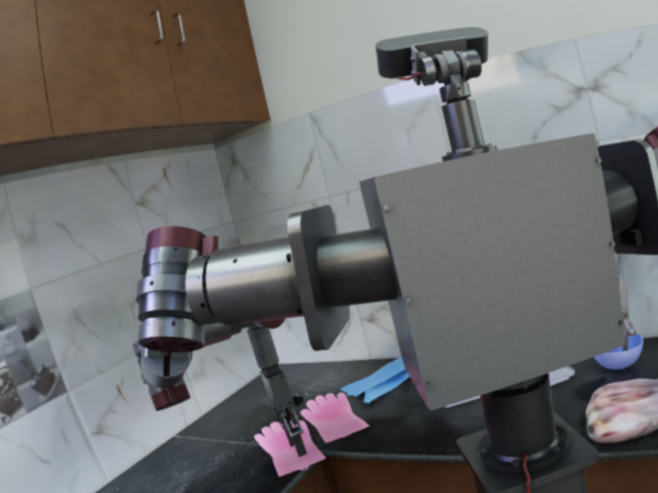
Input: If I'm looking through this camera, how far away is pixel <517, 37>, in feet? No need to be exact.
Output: 4
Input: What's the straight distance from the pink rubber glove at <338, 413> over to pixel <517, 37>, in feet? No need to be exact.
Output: 4
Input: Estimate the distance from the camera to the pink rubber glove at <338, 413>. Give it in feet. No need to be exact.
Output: 5
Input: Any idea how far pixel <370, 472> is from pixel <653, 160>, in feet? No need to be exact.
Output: 3
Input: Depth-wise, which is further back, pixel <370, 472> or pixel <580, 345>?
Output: pixel <370, 472>
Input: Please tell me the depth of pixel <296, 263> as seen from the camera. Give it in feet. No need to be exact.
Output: 2
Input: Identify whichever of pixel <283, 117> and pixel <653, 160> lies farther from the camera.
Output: pixel <283, 117>
